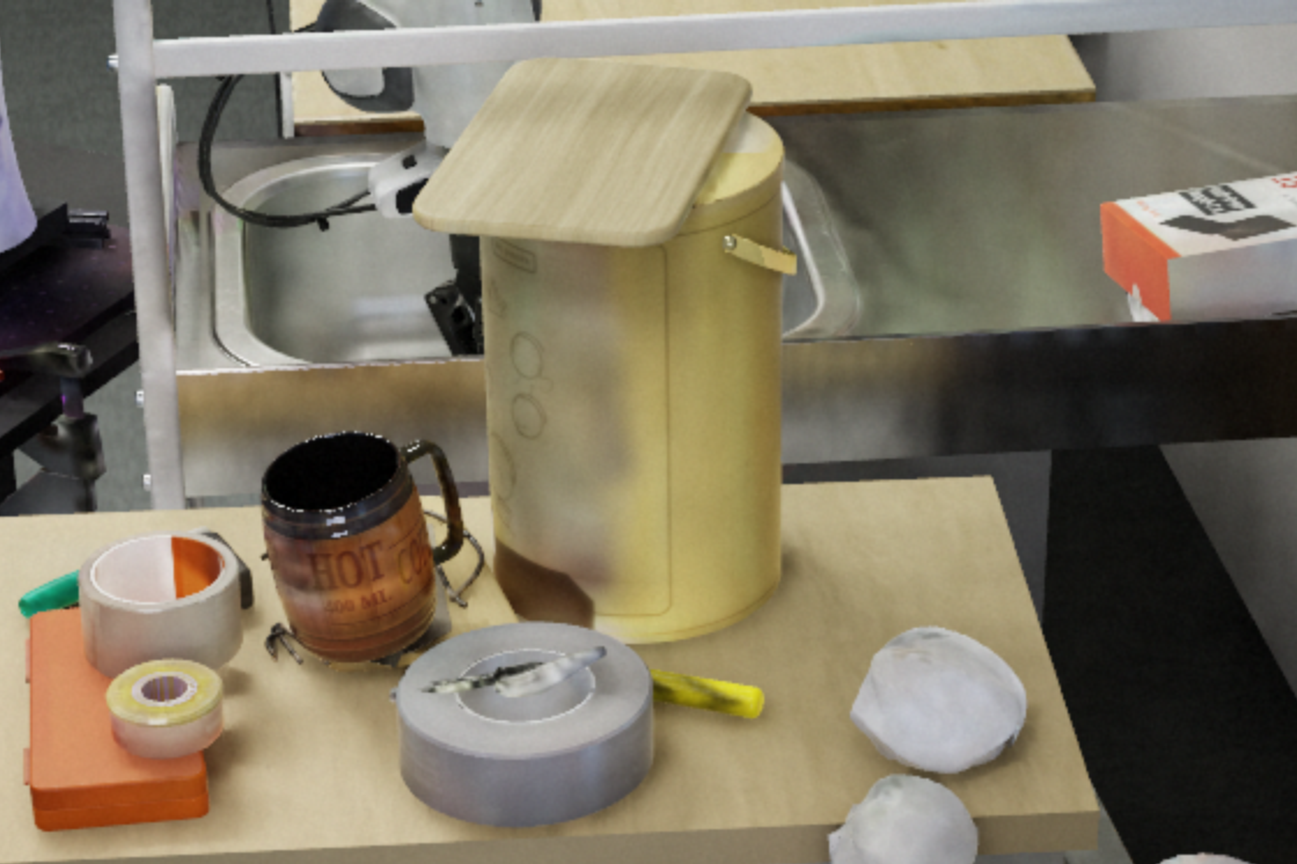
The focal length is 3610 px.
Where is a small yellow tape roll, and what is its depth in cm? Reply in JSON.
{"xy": [188, 703], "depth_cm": 198.8}
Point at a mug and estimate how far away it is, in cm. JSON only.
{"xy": [353, 559], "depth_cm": 205.5}
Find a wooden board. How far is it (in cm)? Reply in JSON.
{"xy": [614, 121], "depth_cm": 210.3}
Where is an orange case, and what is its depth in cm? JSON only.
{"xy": [66, 763], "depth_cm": 198.2}
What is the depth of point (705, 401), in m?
2.085
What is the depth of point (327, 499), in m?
2.137
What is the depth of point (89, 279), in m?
2.961
